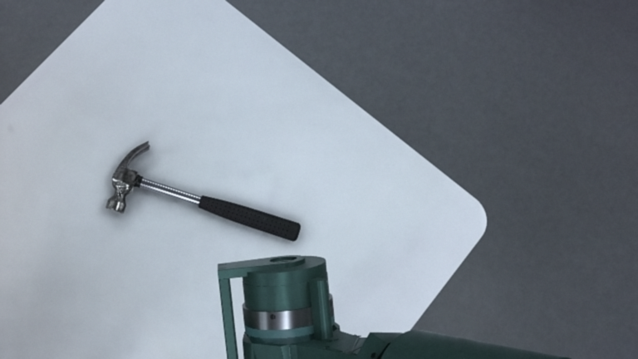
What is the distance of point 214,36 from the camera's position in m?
1.243

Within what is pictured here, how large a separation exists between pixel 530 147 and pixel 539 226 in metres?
0.181

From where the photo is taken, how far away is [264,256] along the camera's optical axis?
1172 mm

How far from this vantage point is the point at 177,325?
3.734ft

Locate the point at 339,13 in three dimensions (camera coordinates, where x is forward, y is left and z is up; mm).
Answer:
(2096, -47, 379)

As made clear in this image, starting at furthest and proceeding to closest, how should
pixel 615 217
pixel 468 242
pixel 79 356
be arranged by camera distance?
pixel 615 217, pixel 468 242, pixel 79 356

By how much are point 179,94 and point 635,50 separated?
132.9 cm

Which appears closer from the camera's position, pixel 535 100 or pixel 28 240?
pixel 28 240

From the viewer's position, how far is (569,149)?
206.8 centimetres

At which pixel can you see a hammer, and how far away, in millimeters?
(132, 178), 1160 millimeters

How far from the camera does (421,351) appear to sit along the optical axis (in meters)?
0.547

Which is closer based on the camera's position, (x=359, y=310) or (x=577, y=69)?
(x=359, y=310)

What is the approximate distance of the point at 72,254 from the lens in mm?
1148

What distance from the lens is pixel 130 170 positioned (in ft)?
3.811

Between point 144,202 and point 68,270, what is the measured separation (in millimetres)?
126

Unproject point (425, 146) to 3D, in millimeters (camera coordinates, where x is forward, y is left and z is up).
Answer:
(2034, -237, 73)

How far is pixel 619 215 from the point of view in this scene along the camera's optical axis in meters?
2.039

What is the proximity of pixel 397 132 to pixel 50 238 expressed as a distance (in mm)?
1038
